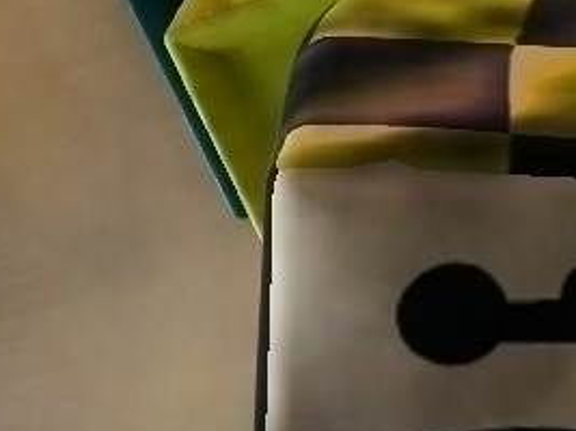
Operator: Tell me which of pixel x=410, y=332 and pixel x=132, y=74 sits nearer to the lens.
Robot: Pixel x=410, y=332.
Operator: Tell me which of pixel x=259, y=210 and pixel x=391, y=141 is more distant from the lens.
Robot: Pixel x=259, y=210.
Operator: Camera distance of pixel x=305, y=401?
Robot: 138 mm.
